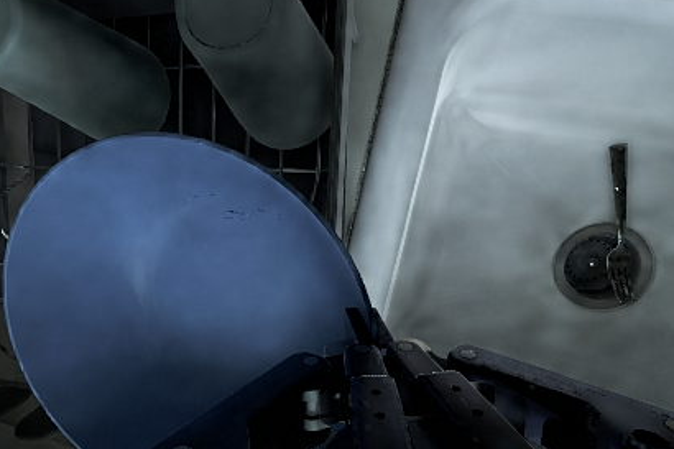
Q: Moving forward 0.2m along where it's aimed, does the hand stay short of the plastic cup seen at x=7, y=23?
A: no
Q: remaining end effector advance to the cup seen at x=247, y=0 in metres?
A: approx. 0.050m
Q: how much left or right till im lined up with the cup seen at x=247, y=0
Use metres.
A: left 0.050m
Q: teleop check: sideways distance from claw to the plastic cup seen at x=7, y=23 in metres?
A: left 0.180m
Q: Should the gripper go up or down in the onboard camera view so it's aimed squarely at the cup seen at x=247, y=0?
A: up
